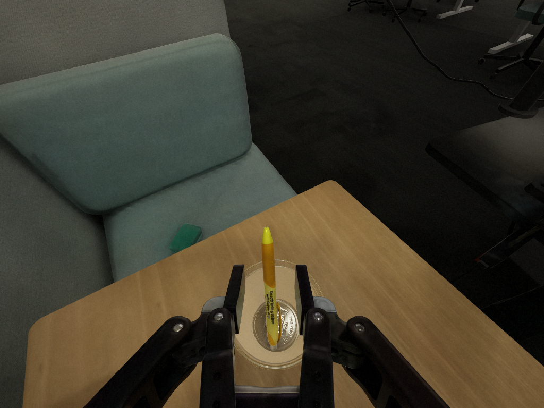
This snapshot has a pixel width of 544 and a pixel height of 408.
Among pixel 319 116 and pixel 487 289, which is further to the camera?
pixel 319 116

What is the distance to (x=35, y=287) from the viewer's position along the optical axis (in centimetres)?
42.0

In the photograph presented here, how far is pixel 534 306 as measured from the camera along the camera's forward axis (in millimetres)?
468

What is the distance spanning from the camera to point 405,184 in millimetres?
1390

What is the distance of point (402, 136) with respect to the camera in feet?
5.54

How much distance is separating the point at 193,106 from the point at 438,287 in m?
0.69

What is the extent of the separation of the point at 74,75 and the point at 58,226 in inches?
14.31

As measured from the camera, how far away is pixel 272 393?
0.08 metres

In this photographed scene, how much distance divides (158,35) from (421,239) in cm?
136.0

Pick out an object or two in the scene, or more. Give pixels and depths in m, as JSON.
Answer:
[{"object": "yellow pen", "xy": [272, 324], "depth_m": 0.231}]

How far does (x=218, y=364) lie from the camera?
8.7 centimetres

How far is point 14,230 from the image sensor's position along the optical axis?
17.24 inches

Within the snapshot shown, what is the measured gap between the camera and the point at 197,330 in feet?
0.36

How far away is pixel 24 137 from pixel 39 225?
20.0 cm

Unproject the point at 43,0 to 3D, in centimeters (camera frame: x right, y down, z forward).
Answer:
(-48.3, -42.9, 47.7)

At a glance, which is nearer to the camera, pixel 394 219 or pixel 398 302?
pixel 398 302

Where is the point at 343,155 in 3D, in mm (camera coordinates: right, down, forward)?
(506, -338, 1586)

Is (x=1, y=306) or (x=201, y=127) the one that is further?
(x=201, y=127)
